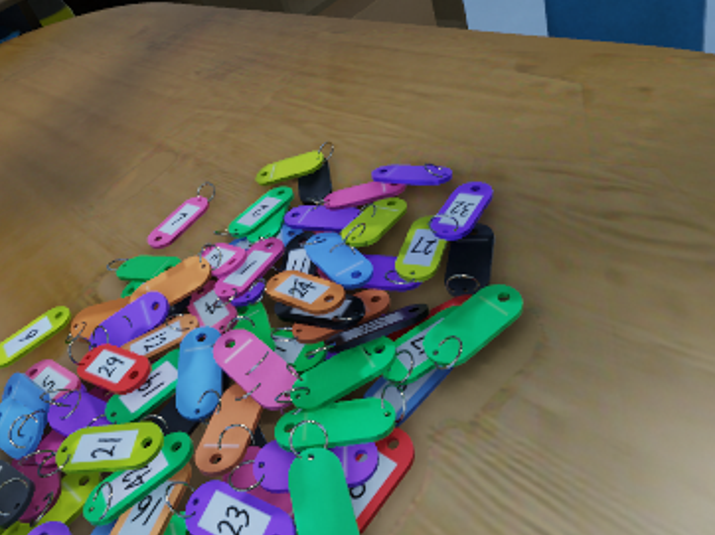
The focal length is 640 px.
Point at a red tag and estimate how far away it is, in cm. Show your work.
Position in the image: (362, 498)
Edge pixels: (353, 509), (408, 434)
Span in the image = √((408 − 353)² + (509 − 434)²) = 93 px
Actual span ≈ 3.4 cm
Depth = focal length × actual span ÷ span in the image = 640 × 3.4 ÷ 93 = 23.4 cm
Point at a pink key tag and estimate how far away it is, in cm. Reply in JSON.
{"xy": [168, 229], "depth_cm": 41.3}
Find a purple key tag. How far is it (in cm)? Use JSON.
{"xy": [137, 310], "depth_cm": 34.3}
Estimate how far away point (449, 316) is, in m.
0.276
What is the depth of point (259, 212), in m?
0.388
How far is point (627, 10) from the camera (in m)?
0.613
